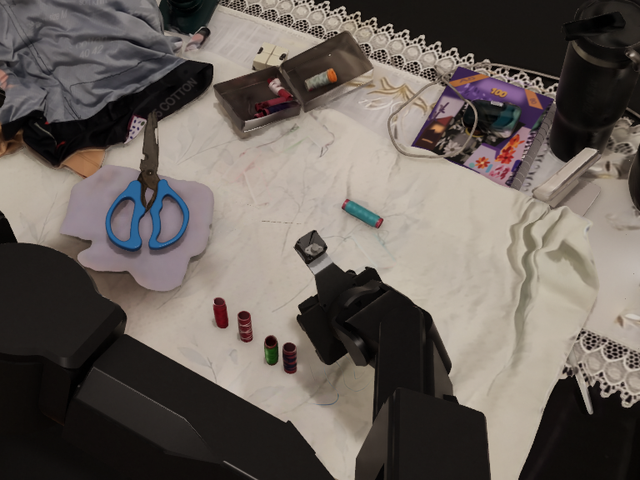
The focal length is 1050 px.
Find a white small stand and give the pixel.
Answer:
[565,178]

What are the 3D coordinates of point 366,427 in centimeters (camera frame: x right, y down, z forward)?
(5.4, 21.8, 121.8)

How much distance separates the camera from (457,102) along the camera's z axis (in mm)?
1471

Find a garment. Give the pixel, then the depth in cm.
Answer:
[109, 120], 143.3 cm

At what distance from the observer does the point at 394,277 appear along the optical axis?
1.328 metres

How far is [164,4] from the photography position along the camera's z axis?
1.570 meters

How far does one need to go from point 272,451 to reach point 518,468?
487mm

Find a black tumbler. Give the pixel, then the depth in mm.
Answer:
(604, 87), 1272 mm

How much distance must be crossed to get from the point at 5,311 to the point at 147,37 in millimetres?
729

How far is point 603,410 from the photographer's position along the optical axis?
48.69 inches

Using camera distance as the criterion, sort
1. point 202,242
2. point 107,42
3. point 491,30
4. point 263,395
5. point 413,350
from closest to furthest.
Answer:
1. point 413,350
2. point 263,395
3. point 202,242
4. point 107,42
5. point 491,30

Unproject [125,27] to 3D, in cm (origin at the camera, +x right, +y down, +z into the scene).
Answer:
(-26.4, -28.8, 141.1)

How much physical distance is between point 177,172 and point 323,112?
0.221m

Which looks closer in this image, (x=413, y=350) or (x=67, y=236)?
(x=413, y=350)

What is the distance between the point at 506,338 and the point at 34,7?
2.484 feet

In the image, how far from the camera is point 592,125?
1337 millimetres

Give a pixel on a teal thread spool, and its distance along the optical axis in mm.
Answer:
[352,209], 1365 mm

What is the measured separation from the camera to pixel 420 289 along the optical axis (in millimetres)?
1318

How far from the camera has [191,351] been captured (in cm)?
127.0

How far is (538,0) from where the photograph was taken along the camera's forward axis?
1596mm

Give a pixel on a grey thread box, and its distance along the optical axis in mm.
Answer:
[347,71], 1498 mm
